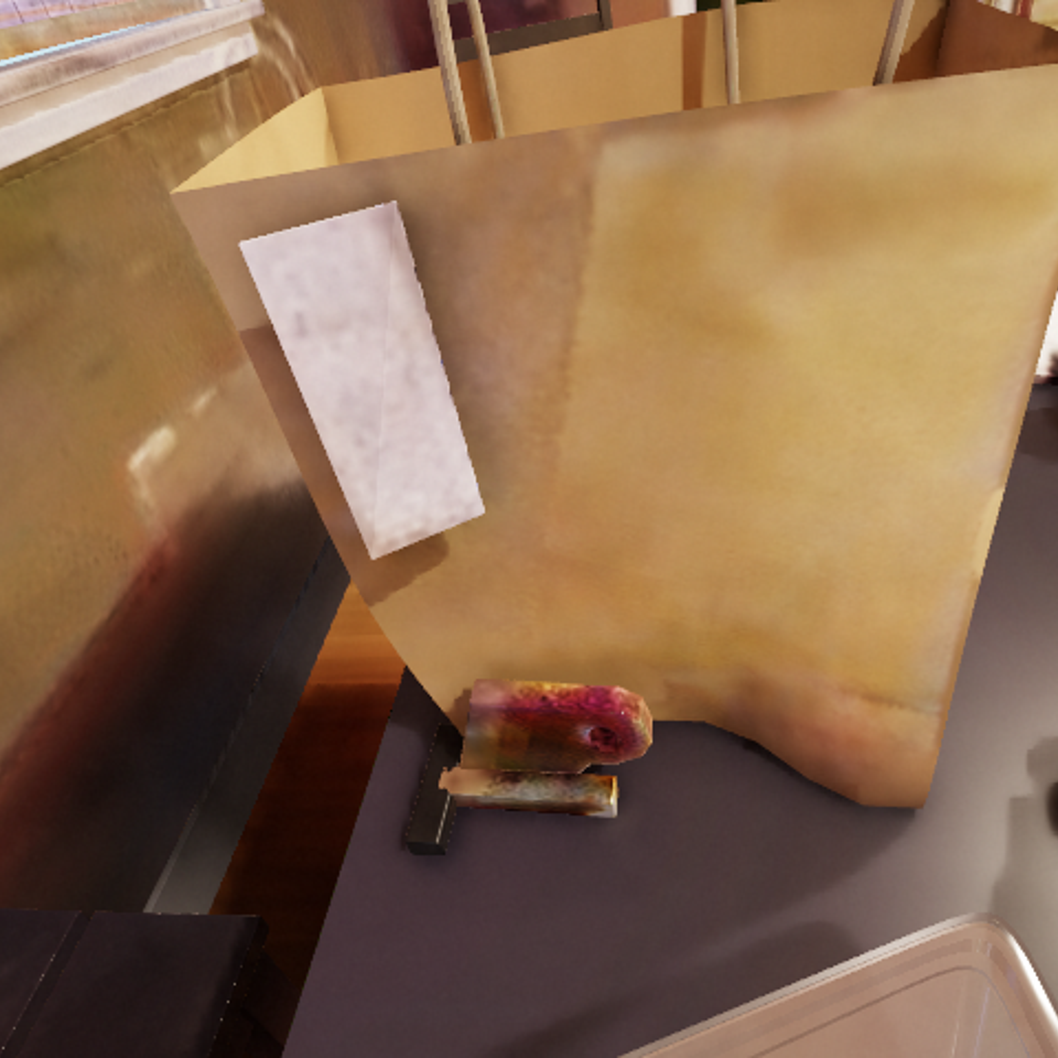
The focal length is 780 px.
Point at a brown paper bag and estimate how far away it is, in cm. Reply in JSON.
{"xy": [761, 347], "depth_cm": 21.2}
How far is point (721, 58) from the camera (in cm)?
25.8
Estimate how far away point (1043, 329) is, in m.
0.199
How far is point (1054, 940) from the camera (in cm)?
27.8
